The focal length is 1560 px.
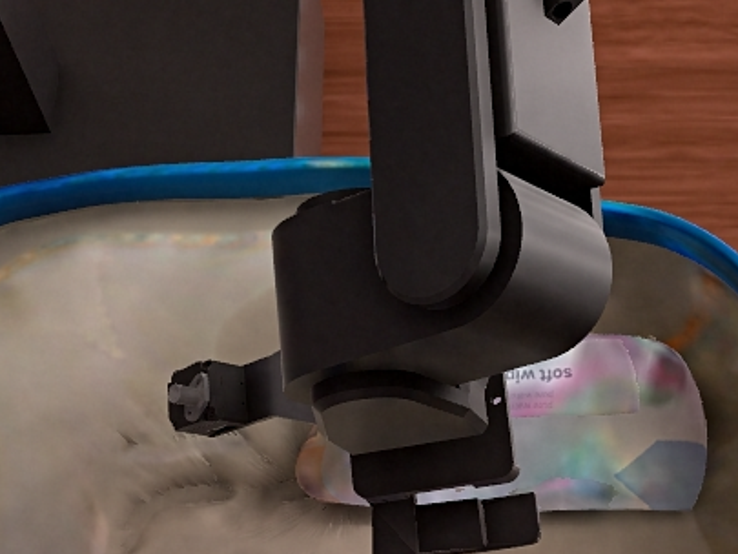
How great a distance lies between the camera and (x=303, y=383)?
0.53 meters

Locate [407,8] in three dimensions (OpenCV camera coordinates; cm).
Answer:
(1.2, -8.8, 50.8)

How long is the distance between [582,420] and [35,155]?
86.2cm

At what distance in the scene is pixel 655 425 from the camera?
2.345ft

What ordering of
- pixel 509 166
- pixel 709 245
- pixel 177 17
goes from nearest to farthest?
1. pixel 509 166
2. pixel 709 245
3. pixel 177 17

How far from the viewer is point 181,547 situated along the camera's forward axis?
27.61 inches

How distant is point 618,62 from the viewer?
5.803ft

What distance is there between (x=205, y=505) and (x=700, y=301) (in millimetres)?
250

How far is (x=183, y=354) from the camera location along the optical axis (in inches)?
28.62

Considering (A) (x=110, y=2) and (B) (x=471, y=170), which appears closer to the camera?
(B) (x=471, y=170)

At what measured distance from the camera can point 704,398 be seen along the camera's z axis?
73.4 centimetres

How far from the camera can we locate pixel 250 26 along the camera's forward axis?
4.952 ft

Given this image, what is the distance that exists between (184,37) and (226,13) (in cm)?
4.8

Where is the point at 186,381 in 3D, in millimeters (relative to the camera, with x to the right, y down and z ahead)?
(-74, 43, 636)

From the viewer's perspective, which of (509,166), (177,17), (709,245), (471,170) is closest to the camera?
(471,170)

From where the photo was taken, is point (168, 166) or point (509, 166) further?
point (168, 166)

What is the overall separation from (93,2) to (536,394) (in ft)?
3.11

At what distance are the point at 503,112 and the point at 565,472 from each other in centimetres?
27.5

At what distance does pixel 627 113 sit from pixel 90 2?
60.3 cm

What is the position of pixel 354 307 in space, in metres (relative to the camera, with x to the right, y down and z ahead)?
(-0.005, 0.010, 0.510)

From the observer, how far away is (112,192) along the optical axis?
2.395 ft

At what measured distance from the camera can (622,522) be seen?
71.7 cm

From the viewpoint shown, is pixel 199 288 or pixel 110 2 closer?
pixel 199 288
